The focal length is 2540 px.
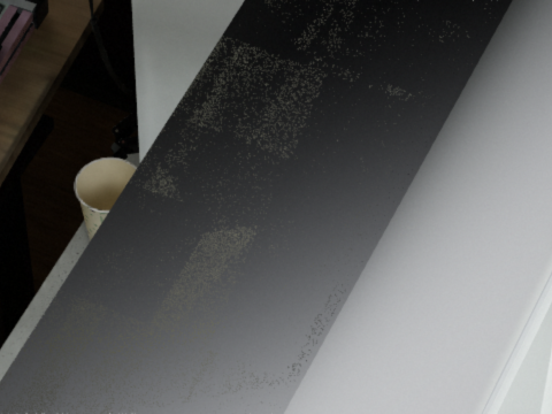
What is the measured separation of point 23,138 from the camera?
3.569m

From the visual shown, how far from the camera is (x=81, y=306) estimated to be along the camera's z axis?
1.289 meters

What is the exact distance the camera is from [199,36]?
2342mm

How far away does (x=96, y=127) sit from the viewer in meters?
4.592

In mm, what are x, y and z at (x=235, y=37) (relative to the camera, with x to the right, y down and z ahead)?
(-22, -90, 1349)

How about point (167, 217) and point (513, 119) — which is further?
point (513, 119)

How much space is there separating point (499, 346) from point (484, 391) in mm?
34

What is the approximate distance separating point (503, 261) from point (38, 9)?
2.093 metres

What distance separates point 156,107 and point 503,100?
103.9 cm

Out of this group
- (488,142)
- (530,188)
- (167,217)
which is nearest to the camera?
(167,217)

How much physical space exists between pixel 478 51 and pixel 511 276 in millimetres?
376

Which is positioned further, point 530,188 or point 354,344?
point 530,188

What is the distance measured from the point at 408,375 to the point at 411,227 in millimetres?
169

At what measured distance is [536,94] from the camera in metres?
1.540

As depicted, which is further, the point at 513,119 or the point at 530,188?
the point at 530,188

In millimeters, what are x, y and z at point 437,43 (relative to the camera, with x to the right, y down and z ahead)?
(86, -87, 1348)

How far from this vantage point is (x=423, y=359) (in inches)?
59.06

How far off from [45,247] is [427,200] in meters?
3.120

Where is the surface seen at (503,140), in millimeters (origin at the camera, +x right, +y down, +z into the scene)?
(133, -39, 1490)

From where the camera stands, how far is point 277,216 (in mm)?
1276

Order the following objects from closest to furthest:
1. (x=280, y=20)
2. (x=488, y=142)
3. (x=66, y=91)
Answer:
(x=280, y=20) → (x=488, y=142) → (x=66, y=91)

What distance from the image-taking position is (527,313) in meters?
1.822

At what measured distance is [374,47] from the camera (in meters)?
1.346
